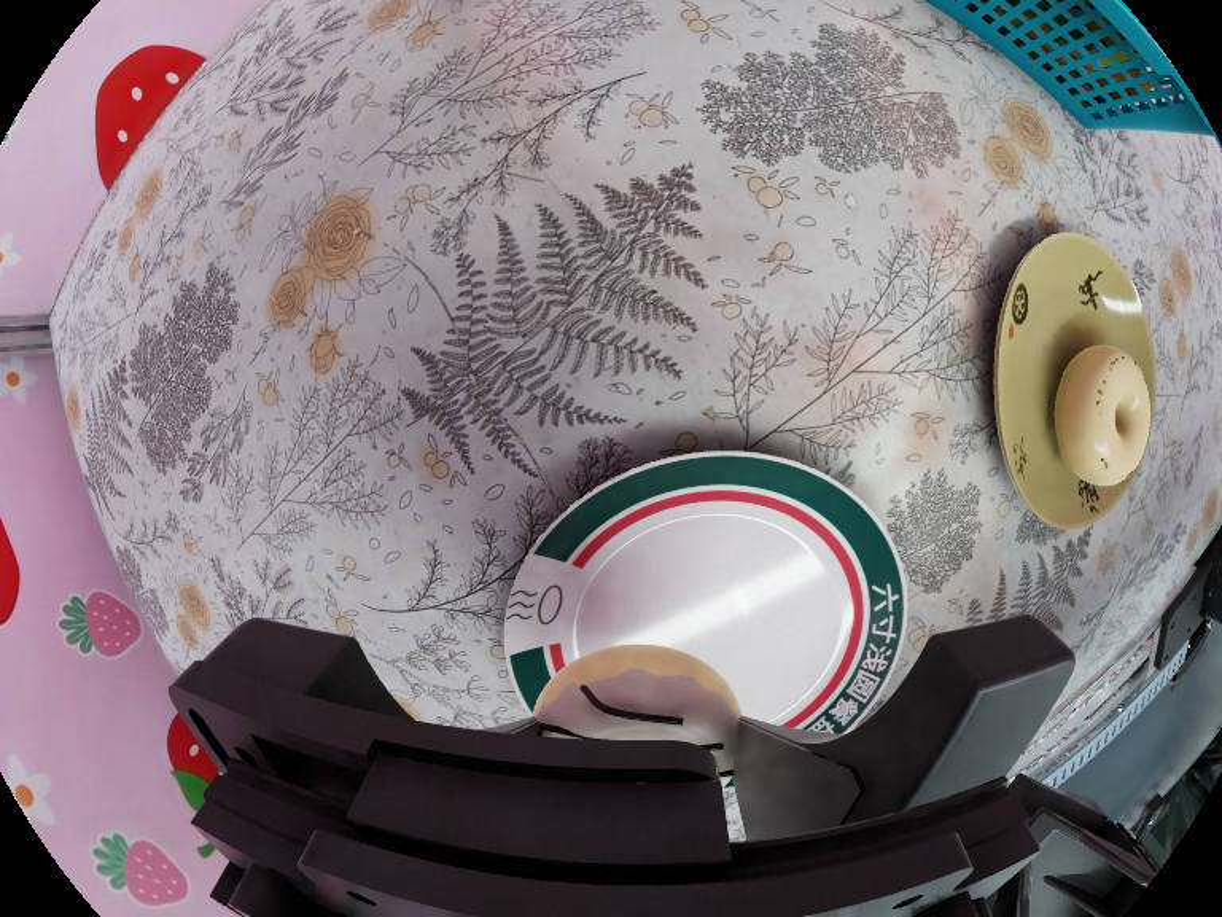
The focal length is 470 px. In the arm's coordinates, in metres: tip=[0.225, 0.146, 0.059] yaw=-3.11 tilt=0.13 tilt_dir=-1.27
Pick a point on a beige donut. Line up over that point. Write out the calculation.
Beige donut: at (1093, 378)
Spot straight below the gripper: (641, 629)
Offset right in the image ~ 0.211 m
Offset up in the image ~ 0.121 m
Image right, in the arm's axes = (cos(yaw), sin(yaw)) = (cos(-3.11), sin(-3.11)) = (-1.000, -0.032)
Image up, in the arm's axes = (-sin(yaw), cos(yaw)) = (0.032, -1.000)
Move = offset right * image right + offset up * image up = 0.211 * (-1.000, -0.032) + 0.121 * (0.032, -1.000) = (-0.207, -0.128) m
Goal = tip + move = (0.225, 0.146) + (-0.207, -0.128) = (0.018, 0.018) m
Length of the move = sqrt((-0.207)**2 + (-0.128)**2) = 0.243 m
Lined up to begin with (within 0.02 m)? 0.243 >= 0.02, so no
